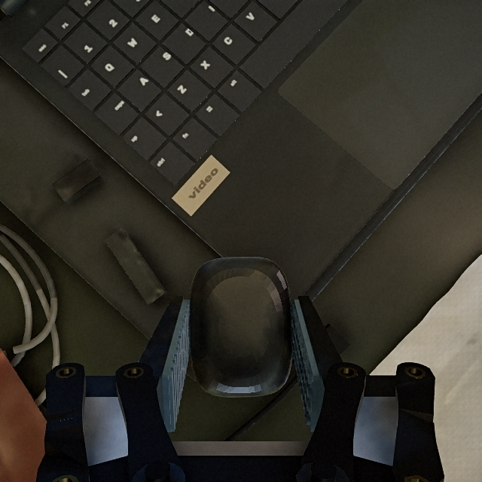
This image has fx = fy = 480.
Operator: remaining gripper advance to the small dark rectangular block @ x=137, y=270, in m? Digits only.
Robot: 0.047
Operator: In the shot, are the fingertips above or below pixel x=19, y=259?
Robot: below
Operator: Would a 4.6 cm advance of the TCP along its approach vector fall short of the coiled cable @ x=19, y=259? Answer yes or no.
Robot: yes
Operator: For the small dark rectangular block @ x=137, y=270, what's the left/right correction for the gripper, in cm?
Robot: left: 5.5
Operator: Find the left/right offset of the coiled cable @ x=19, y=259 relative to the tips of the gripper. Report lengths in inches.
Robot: left: 5.1
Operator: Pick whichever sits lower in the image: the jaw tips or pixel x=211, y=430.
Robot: pixel x=211, y=430
